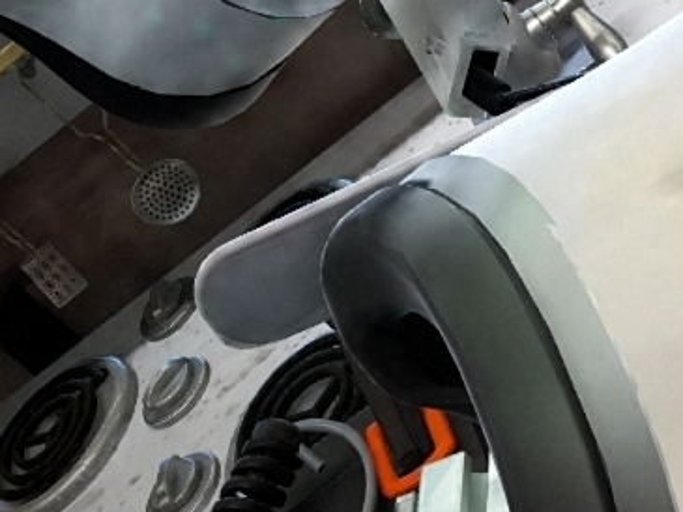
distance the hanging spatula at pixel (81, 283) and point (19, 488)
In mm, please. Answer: 137mm.
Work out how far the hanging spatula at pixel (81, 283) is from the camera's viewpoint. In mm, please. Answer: 955mm.
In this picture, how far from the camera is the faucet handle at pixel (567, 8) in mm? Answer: 812mm.
